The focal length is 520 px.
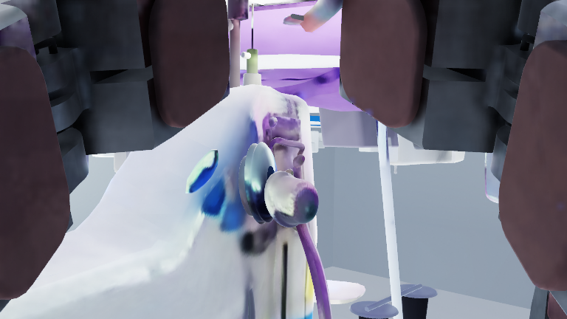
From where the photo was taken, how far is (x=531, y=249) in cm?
6.9

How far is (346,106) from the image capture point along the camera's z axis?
0.728m

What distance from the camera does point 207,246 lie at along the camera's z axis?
235 millimetres

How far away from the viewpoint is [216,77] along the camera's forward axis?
128mm

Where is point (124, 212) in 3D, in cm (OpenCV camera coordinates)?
(-8.2, 2.7, 27.0)

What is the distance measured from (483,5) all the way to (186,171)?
0.610 feet

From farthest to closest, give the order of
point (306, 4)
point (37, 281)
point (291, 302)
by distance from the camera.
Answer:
1. point (306, 4)
2. point (291, 302)
3. point (37, 281)

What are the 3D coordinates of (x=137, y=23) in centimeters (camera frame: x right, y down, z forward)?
(-2.8, -2.6, 9.9)

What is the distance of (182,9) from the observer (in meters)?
0.108

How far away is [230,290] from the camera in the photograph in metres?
0.243

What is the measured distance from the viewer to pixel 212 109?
279 mm

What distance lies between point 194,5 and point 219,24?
0.043ft

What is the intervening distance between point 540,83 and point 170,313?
0.608ft

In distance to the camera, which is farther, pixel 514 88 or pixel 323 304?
pixel 323 304

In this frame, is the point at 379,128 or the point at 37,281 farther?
the point at 379,128

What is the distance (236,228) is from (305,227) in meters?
0.041

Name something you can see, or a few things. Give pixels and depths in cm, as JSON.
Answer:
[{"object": "sewing machine knob", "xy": [284, 207], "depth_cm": 23.1}, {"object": "white thread stand pole", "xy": [395, 274], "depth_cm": 103.1}]

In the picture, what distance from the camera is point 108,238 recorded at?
0.253 metres
